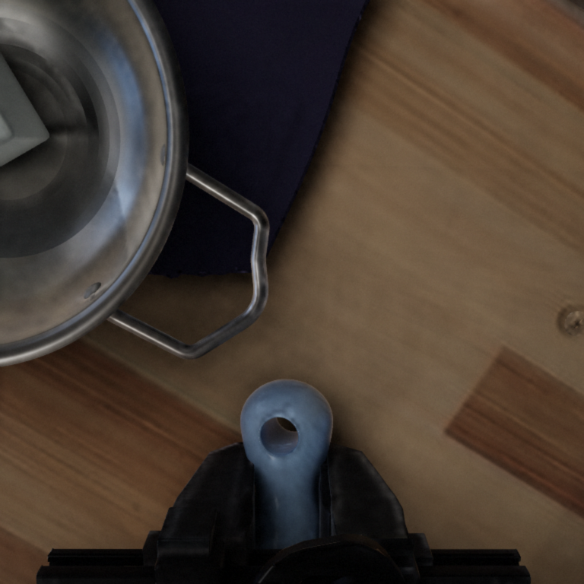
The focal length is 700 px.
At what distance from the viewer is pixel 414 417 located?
0.195 meters

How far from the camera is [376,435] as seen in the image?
19.6 centimetres

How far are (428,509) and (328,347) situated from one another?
0.055 meters

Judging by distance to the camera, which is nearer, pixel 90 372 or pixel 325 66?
pixel 325 66

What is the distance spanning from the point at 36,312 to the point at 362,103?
0.310ft

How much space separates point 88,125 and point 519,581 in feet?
0.453

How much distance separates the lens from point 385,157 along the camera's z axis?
0.182 meters

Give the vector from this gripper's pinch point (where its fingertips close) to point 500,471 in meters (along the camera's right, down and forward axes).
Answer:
(0.060, -0.001, 0.009)

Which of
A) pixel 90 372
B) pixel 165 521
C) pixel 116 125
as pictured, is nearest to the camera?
pixel 165 521

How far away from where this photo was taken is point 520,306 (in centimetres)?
18.9

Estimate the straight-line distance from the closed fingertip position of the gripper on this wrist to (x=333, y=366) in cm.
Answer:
3.3

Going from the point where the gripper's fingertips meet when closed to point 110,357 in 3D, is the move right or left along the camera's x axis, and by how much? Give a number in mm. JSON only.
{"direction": "left", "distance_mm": 48}

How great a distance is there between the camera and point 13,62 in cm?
16.5

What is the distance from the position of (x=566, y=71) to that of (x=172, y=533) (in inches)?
5.68

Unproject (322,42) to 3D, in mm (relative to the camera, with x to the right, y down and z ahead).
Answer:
(7, -59, 167)

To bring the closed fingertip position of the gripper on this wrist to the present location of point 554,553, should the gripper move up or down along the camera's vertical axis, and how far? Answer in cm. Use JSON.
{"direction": "down", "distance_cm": 2.4}

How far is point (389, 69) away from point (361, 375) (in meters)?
0.080

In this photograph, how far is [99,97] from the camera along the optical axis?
16.5 centimetres

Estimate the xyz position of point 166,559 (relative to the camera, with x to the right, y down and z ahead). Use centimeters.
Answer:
(-2.4, 5.2, 13.6)

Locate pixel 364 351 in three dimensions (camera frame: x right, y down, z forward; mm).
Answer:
(20, 16, 191)

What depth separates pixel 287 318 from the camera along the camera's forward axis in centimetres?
19.0

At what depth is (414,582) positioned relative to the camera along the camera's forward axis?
136 millimetres

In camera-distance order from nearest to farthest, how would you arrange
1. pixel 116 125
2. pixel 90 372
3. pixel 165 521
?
pixel 165 521 < pixel 116 125 < pixel 90 372

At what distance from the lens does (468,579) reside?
0.141m

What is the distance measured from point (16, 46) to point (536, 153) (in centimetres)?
13.0

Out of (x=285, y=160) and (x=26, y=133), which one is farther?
(x=285, y=160)
